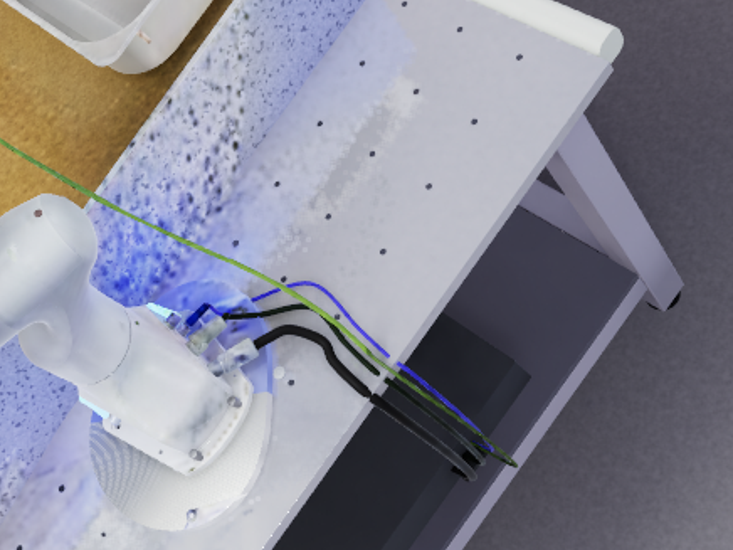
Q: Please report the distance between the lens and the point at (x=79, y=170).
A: 1.51 m
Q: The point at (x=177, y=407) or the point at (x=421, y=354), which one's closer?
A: the point at (x=177, y=407)
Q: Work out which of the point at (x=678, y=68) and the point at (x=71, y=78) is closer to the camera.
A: the point at (x=71, y=78)
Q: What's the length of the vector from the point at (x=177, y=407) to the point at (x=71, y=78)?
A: 0.46 m
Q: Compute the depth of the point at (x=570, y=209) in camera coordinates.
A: 2.10 m
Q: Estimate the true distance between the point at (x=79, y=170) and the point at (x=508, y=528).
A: 1.06 m
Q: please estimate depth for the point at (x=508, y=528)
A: 2.18 m
